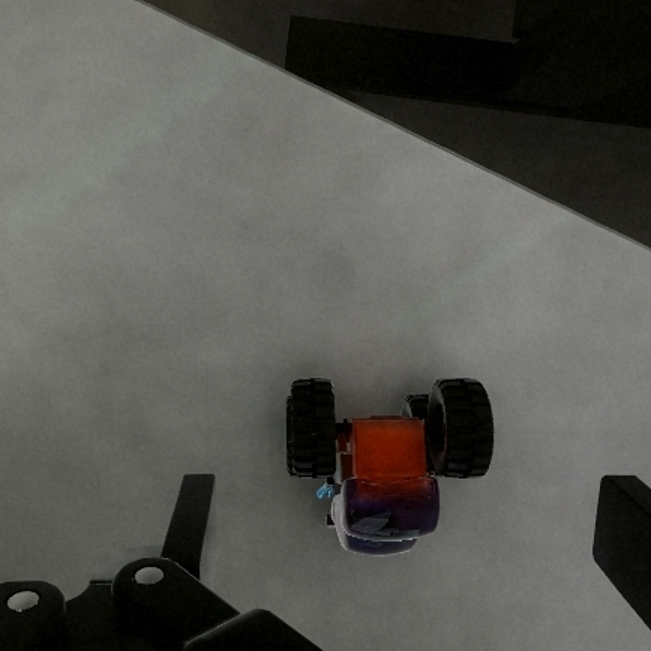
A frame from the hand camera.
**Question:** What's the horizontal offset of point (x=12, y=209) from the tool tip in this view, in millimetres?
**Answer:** Left 118 mm.

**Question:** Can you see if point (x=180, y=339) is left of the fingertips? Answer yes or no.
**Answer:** Yes.

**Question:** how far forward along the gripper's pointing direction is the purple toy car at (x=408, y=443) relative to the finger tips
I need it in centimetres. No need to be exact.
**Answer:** ~2 cm.

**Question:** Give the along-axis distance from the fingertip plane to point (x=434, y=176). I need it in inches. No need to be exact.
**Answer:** ~3 in.

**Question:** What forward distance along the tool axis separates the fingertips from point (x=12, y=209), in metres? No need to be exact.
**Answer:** ~0.09 m.

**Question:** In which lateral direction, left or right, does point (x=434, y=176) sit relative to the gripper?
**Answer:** Right.

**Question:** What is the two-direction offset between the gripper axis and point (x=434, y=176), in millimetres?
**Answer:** Right 24 mm, then up 72 mm.

